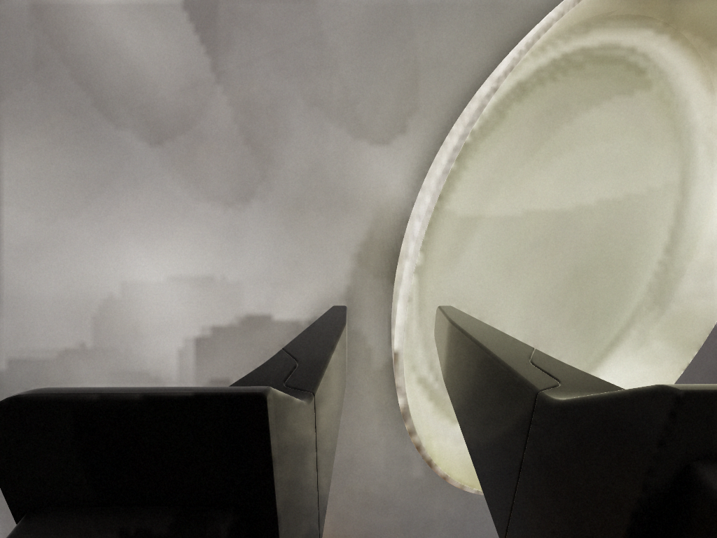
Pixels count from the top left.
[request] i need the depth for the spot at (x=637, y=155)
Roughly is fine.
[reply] 0.16 m
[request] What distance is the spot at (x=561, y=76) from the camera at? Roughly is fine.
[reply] 0.13 m
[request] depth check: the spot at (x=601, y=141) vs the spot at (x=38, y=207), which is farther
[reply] The spot at (x=601, y=141)
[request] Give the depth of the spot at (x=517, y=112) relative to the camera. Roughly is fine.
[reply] 0.13 m
